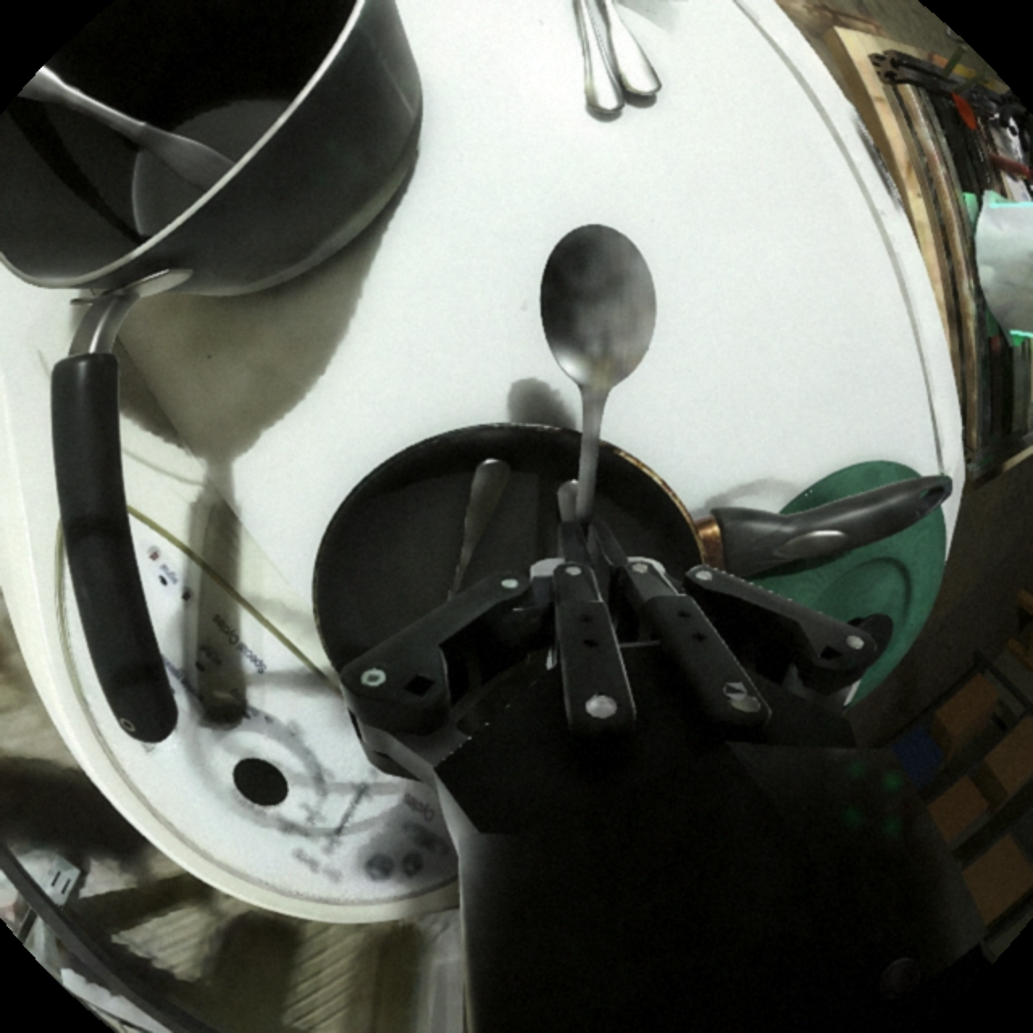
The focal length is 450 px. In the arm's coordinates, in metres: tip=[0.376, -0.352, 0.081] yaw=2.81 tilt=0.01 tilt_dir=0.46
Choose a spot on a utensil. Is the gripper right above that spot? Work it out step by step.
Utensil: pixel (189, 160)
Spot straight below the gripper: (565, 497)
Error right in the picture ≈ -0.165 m
Error up in the picture ≈ 0.175 m
Picture right, in the arm's axes = (cos(yaw), sin(yaw)) = (cos(2.81), sin(2.81)) = (-0.946, 0.326)
Picture up, in the arm's axes = (-sin(yaw), cos(yaw)) = (-0.326, -0.946)
Move = error right · picture right + error up · picture up = -0.165 · (-0.946, 0.326) + 0.175 · (-0.326, -0.946) = (0.099, -0.219) m
Goal = tip + move = (0.376, -0.352) + (0.099, -0.219) = (0.475, -0.571) m
Length of the move = √(0.099² + (-0.219)²) = 0.240 m
Lined up (within 0.02 m)? 0.240 ≥ 0.02, so no
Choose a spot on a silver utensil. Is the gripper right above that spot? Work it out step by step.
Silver utensil: pixel (623, 54)
Spot straight below the gripper: (565, 497)
Error right in the picture ≈ 0.031 m
Error up in the picture ≈ 0.232 m
Picture right, in the arm's axes = (cos(yaw), sin(yaw)) = (cos(2.81), sin(2.81)) = (-0.946, 0.326)
Picture up, in the arm's axes = (-sin(yaw), cos(yaw)) = (-0.326, -0.946)
Move = error right · picture right + error up · picture up = 0.031 · (-0.946, 0.326) + 0.232 · (-0.326, -0.946) = (-0.105, -0.209) m
Goal = tip + move = (0.376, -0.352) + (-0.105, -0.209) = (0.271, -0.561) m
Length of the move = √((-0.105)² + (-0.209)²) = 0.234 m
Lined up (within 0.02 m)? 0.234 ≥ 0.02, so no
